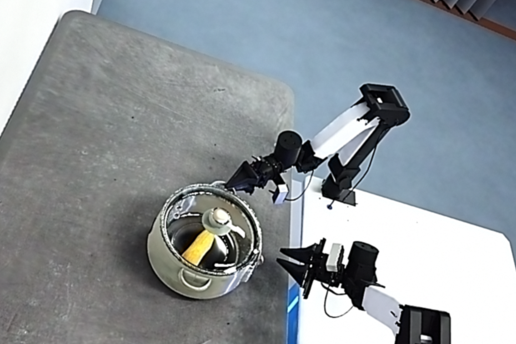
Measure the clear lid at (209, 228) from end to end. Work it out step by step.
Real size ~ 23.5 cm
Endpoints: (164, 206), (258, 253)
Size in the image = sqrt((258 - 164)**2 + (253 - 206)**2) = 105 px
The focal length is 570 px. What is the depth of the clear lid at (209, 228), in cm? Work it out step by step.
Distance from the camera = focal length * real size / size in the image = 570 * 23.5 / 105 = 127.6 cm
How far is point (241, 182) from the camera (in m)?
1.387
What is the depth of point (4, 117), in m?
1.367
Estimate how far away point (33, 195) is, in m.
1.312
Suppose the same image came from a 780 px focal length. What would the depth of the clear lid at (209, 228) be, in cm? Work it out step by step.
Distance from the camera = focal length * real size / size in the image = 780 * 23.5 / 105 = 174.6 cm
